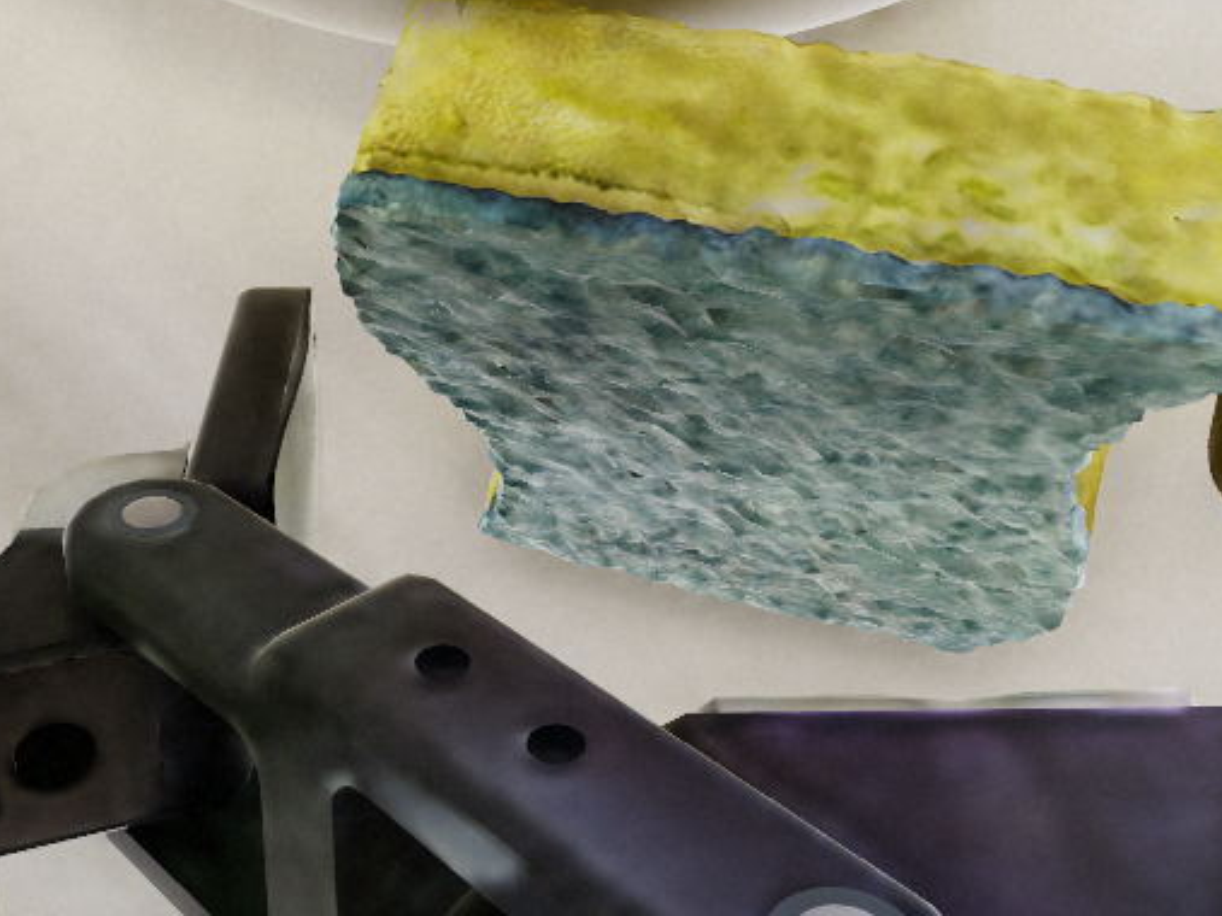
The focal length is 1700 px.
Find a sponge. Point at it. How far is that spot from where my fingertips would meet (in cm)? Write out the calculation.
Where the fingertips would meet: at (750, 316), depth ≈ 17.2 cm
Sponge: at (671, 403), depth ≈ 15.9 cm
Forward = object depth - fingertip depth = 15.9 - 17.2 = -1.3 cm
Right of the fingertips ≈ -0.9 cm
Down from the fingertips ≈ 0.8 cm
Straight-line distance = √(forward² + right² + down²) = √((-1.3)² + (-0.9)² + 0.8²) = 1.8 cm
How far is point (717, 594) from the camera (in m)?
0.227
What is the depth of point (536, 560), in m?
0.247
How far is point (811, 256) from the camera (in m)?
0.124
